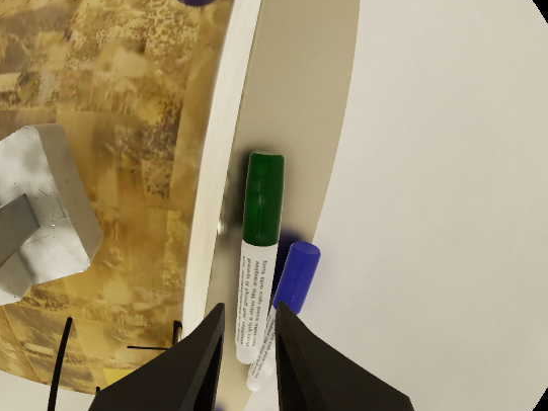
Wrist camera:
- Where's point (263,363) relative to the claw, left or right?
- Right, I think.
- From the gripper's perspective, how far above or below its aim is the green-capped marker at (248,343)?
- Jog 40 mm down.
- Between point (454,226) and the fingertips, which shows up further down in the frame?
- In the frame, the fingertips appear further down.
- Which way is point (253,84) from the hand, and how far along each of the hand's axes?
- Looks like 0 mm right, 101 mm up and 30 mm forward.
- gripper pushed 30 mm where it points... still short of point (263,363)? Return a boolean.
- false
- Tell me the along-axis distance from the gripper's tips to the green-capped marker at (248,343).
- 13 mm in the pointing direction.
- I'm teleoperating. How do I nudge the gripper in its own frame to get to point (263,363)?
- In the gripper frame, the offset from the fingertips to point (263,363) is 11 mm right, 70 mm down and 18 mm forward.
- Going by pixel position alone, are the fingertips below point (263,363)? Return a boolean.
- False.
